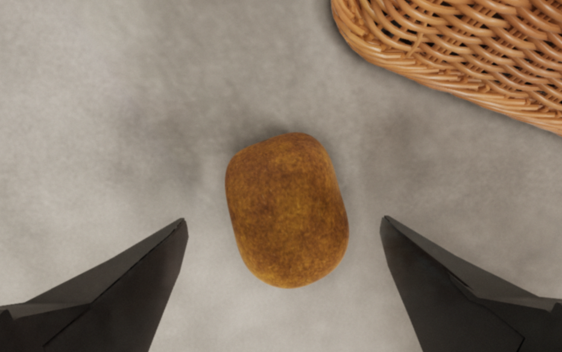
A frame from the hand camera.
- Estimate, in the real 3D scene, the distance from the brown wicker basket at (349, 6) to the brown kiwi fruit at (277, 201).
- around 104mm
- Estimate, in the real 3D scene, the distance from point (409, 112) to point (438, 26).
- around 44mm
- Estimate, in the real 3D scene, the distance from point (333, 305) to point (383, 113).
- around 114mm
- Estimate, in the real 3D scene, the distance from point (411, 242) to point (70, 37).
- around 190mm
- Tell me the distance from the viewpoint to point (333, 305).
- around 173mm
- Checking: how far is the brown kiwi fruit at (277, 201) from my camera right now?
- around 118mm
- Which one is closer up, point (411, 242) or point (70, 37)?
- point (411, 242)
